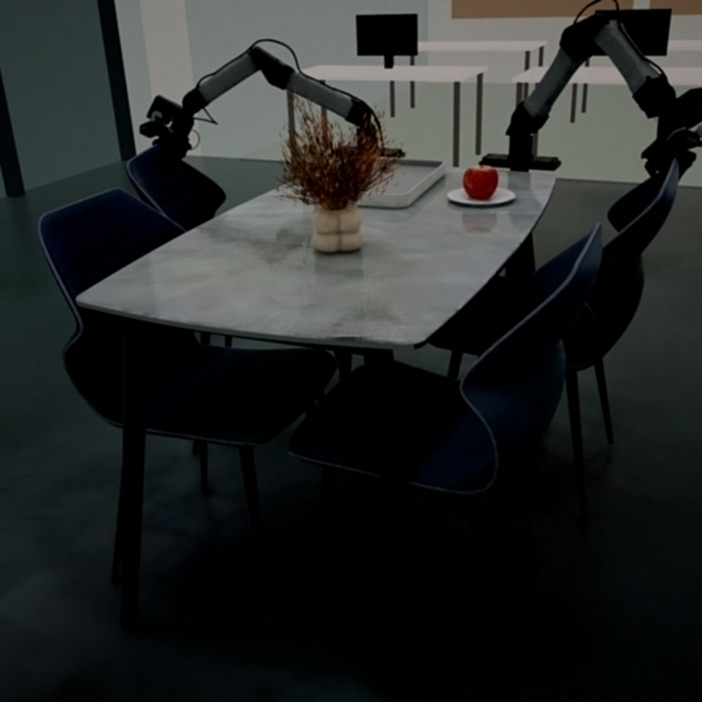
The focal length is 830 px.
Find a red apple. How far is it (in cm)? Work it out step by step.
Position in the image: (474, 182)
Edge pixels: (462, 181), (498, 181)
Size in pixels = 498 - 462 = 36 px
Actual size: about 8.1 cm
Depth = focal length * actual size / size in pixels = 830 * 8.1 / 36 = 186.8 cm
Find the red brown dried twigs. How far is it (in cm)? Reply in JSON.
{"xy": [333, 194], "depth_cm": 153.6}
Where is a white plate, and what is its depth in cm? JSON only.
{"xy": [504, 194], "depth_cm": 195.3}
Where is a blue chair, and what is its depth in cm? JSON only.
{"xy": [630, 217], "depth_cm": 195.6}
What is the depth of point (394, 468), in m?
1.336
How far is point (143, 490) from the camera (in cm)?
218.9
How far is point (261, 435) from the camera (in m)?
1.549
